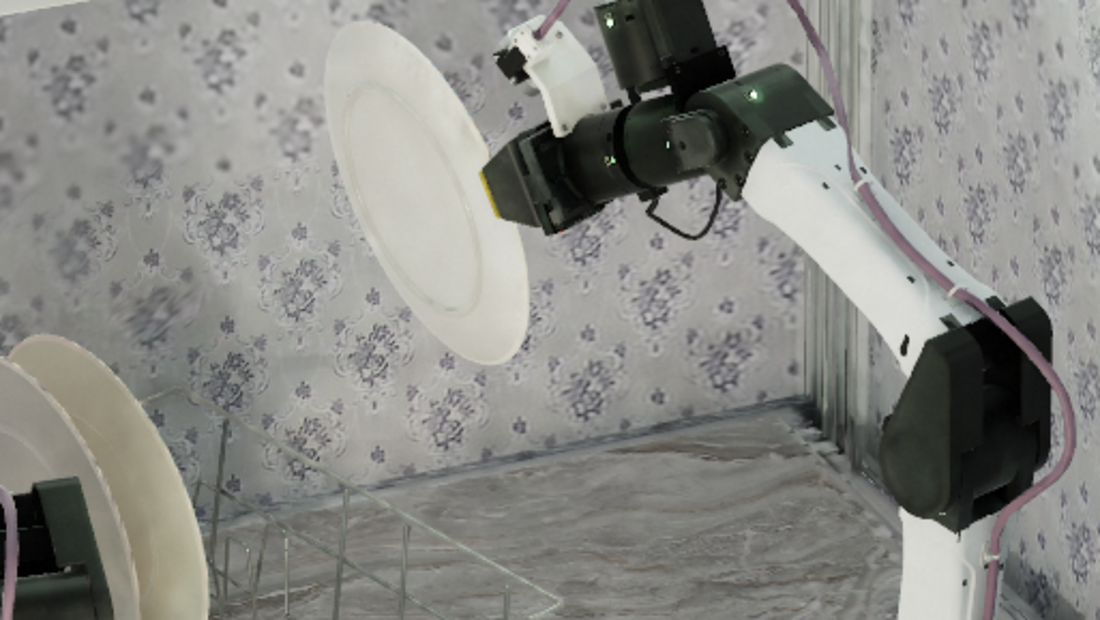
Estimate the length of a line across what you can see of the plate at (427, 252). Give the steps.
Actual size: about 25.1 cm
Opposite edges: (344, 28), (510, 359)
Apparent size = sqrt((510 - 344)^2 + (359 - 28)^2) = 370 px
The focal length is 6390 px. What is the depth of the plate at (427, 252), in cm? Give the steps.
Depth = focal length * actual size / apparent size = 6390 * 25.1 / 370 = 433.5 cm
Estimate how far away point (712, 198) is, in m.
4.805
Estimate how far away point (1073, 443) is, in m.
3.917
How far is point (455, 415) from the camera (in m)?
4.778
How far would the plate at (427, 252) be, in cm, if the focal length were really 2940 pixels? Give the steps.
Depth = focal length * actual size / apparent size = 2940 * 25.1 / 370 = 199.4 cm
